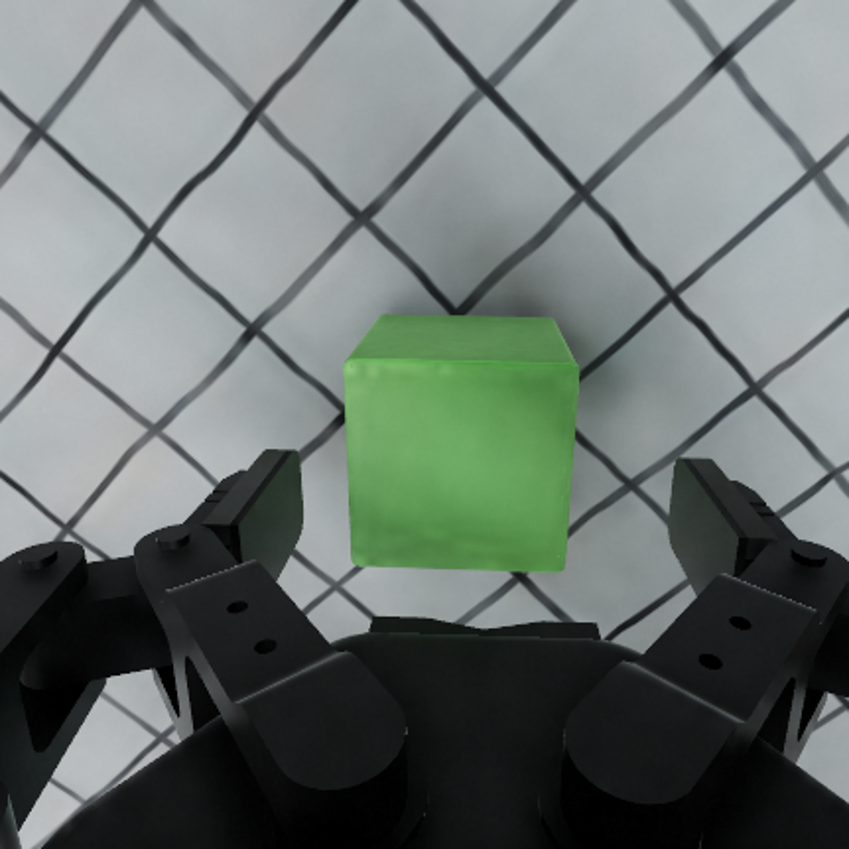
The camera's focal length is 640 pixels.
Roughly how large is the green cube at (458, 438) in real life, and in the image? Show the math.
Real size ≈ 6.6 cm
Edge pixels: (455, 569), (462, 315)
Size in the image = √((462 − 455)² + (569 − 315)²) = 254 px
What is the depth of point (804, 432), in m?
0.191
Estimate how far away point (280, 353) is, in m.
0.190
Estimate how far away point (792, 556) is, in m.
0.100
